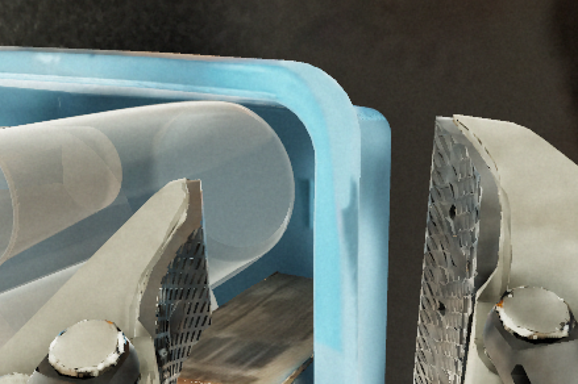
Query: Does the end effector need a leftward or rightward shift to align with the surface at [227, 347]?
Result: Left.
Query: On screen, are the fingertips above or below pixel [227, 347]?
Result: Above.
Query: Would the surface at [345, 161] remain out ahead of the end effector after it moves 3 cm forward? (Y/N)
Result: N.
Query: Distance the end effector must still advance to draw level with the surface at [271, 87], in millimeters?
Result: Around 29 mm.
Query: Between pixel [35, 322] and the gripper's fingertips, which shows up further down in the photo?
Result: Pixel [35, 322].
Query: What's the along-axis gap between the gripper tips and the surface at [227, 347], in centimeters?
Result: Around 1.4 cm.
